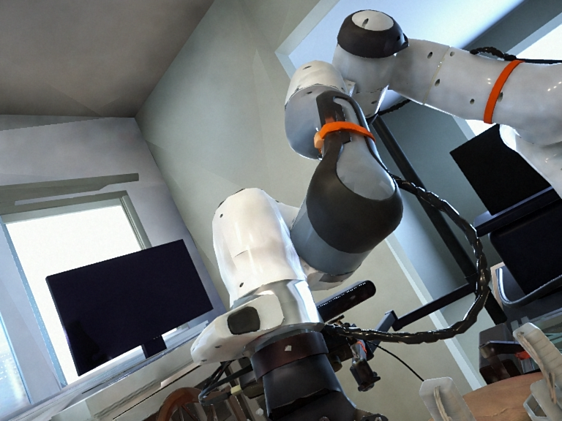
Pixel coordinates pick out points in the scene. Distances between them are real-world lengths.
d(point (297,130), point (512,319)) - 80.7 cm
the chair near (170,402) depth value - 140.8 cm
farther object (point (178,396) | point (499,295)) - point (178,396)
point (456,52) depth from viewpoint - 66.4 cm
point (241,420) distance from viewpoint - 149.6 cm
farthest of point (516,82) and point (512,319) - point (512,319)
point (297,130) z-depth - 55.2 cm
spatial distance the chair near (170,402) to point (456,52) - 143.0 cm
